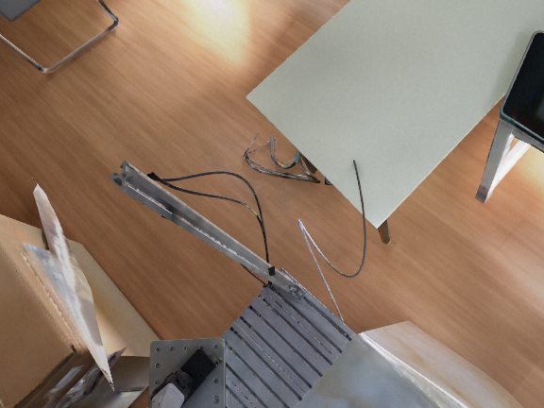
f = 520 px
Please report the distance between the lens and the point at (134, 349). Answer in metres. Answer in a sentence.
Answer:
The depth of the point at (134, 349) is 1.97 m.
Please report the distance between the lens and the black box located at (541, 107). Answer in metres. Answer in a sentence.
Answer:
In this image, the depth of the black box located at (541, 107) is roughly 1.38 m.
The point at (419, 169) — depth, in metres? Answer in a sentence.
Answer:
Measured from the camera, the point at (419, 169) is 1.47 m away.
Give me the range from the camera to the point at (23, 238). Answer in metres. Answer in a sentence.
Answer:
The camera is separated from the point at (23, 238) by 2.01 m.
